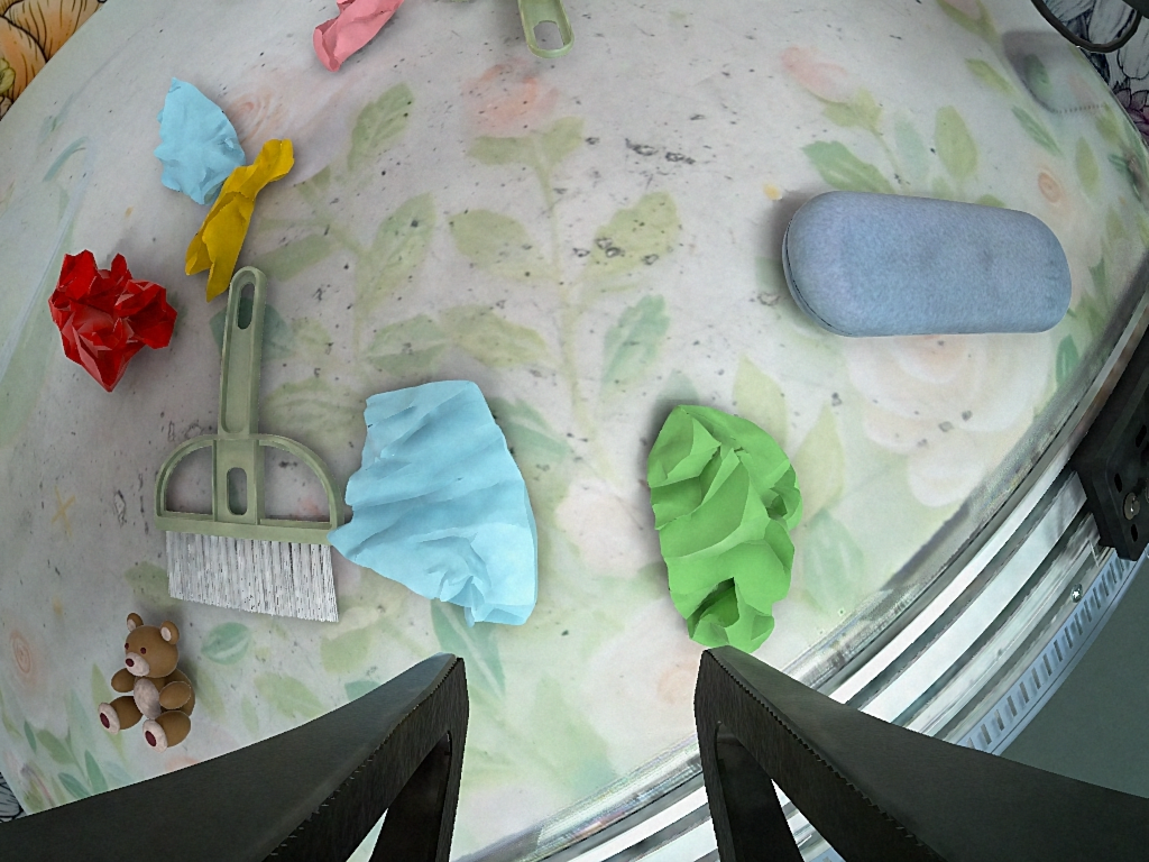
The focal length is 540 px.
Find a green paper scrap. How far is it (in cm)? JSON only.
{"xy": [744, 564], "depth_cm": 19.7}
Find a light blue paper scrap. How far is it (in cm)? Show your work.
Location: (422, 477)
Edge pixels: (431, 383), (431, 599)
Size in the image = 599 - 383 = 216 px
Actual size ~ 7.7 cm
Distance = focal length * actual size / size in the image = 540 * 7.7 / 216 = 19.2 cm
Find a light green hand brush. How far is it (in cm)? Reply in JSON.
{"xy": [236, 376], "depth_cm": 20.6}
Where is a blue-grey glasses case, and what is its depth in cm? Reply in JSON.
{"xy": [1002, 264], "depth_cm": 17.2}
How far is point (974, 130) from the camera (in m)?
0.213
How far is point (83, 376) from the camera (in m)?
0.214
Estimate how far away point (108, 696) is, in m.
0.204
